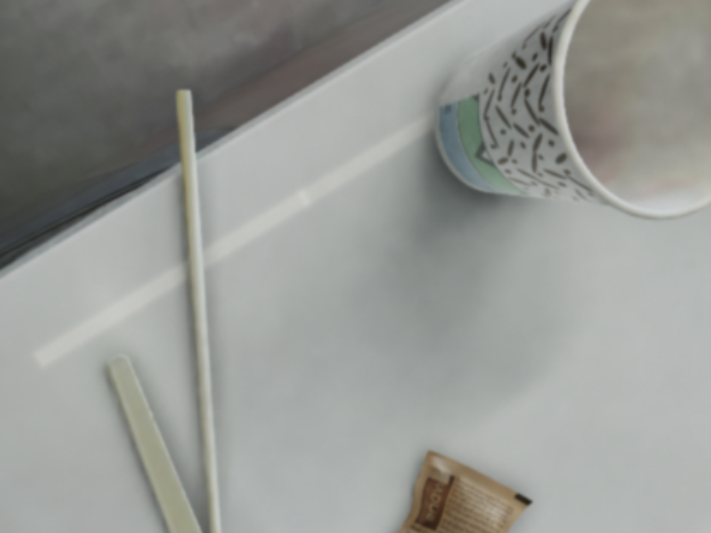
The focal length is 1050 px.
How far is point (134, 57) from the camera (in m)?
1.243
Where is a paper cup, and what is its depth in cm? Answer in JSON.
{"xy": [625, 126], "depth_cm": 43.0}
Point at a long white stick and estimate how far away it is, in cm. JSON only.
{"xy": [185, 133], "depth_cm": 40.8}
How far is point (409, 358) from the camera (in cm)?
46.3
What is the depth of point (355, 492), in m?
0.463
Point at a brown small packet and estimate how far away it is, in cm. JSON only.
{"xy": [438, 519], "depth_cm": 47.4}
